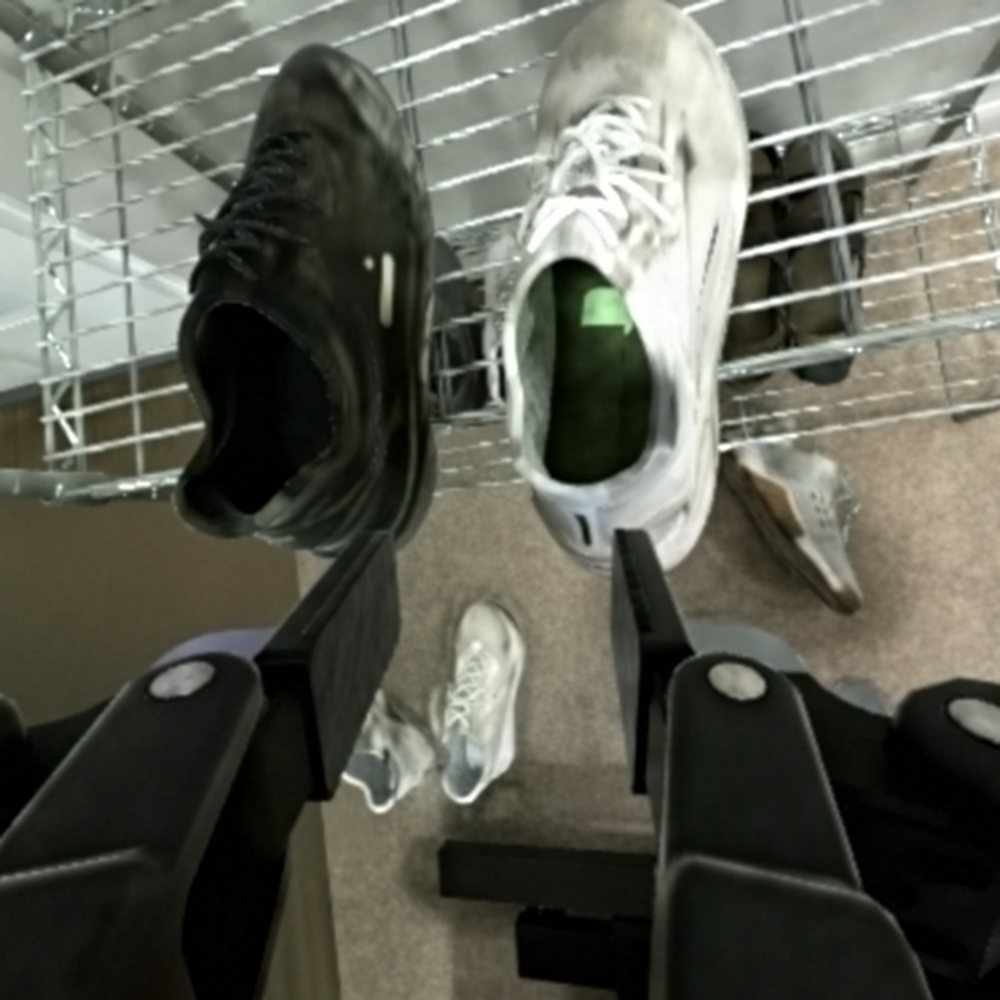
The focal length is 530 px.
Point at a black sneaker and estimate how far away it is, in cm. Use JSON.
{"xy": [301, 424], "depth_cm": 31.2}
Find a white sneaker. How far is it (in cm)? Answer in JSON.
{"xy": [671, 226], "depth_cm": 21.7}
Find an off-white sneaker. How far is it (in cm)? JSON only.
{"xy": [494, 738], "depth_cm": 81.4}
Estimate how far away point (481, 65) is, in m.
0.547
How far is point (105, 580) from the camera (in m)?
1.128
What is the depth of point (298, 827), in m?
0.992
